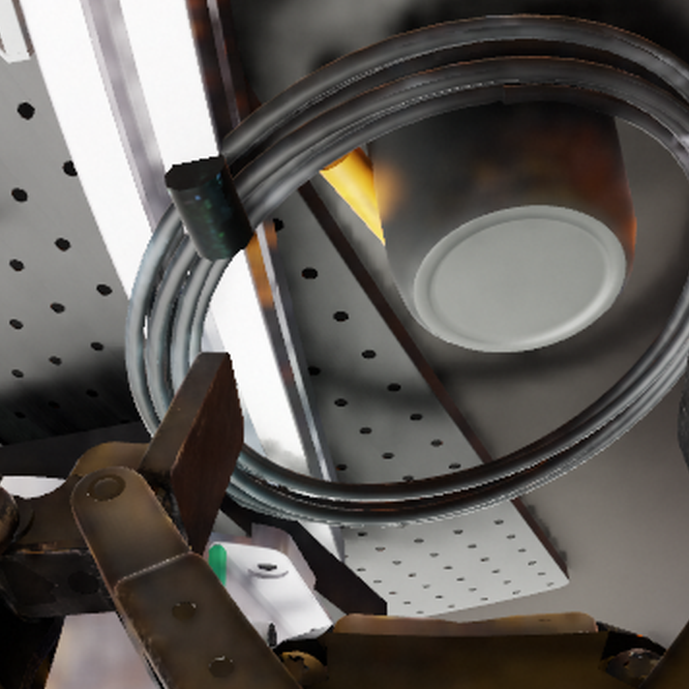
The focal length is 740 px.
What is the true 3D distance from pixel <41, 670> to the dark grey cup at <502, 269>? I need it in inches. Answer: Approximately 5.4in.
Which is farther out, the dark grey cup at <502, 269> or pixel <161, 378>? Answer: Pixel <161, 378>.
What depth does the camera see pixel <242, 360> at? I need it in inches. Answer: Approximately 9.1in.
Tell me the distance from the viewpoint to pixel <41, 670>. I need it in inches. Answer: Approximately 4.1in.
